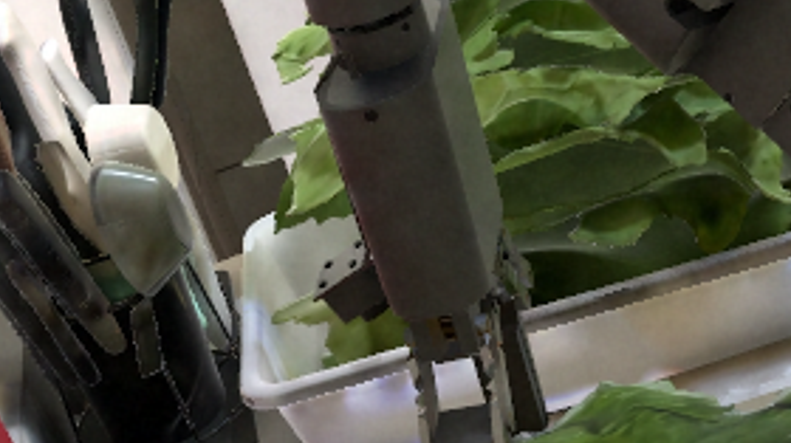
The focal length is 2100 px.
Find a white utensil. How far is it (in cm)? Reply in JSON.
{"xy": [134, 142], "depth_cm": 112.6}
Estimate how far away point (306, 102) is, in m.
2.220
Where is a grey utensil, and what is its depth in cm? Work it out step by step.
Position in the image: (131, 221)
Edge pixels: (118, 270), (194, 247)
Span in pixels = √((194 − 118)² + (270 − 247)²) = 79 px
True span ≈ 4.3 cm
Distance from the camera = focal length × true span ÷ span in pixels = 2100 × 4.3 ÷ 79 = 114.3 cm
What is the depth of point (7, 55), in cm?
114.9
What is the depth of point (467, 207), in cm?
78.8
